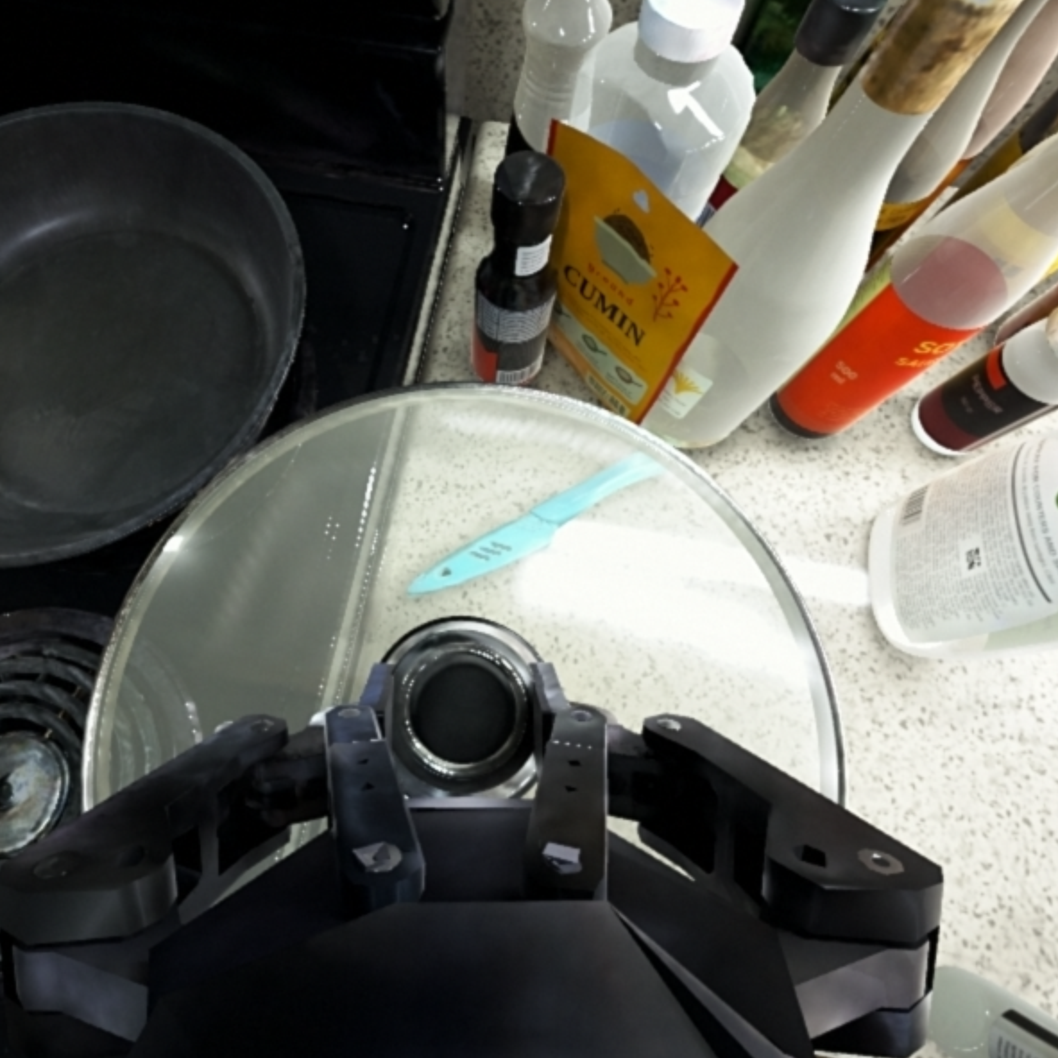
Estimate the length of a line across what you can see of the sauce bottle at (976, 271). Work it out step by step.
True span ≈ 5.6 cm
Opposite edges: (932, 218), (1007, 308)
Apparent span = sqrt((1007 - 932)^2 + (308 - 218)^2) = 117 px
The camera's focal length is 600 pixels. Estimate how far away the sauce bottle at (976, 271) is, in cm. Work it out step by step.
Depth = focal length * true span / apparent span = 600 * 5.6 / 117 = 28.7 cm
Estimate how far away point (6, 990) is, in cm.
8.7
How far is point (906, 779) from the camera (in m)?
0.356
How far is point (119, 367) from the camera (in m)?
0.356
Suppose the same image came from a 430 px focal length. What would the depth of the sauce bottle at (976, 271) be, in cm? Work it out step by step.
Depth = focal length * true span / apparent span = 430 * 5.6 / 117 = 20.6 cm
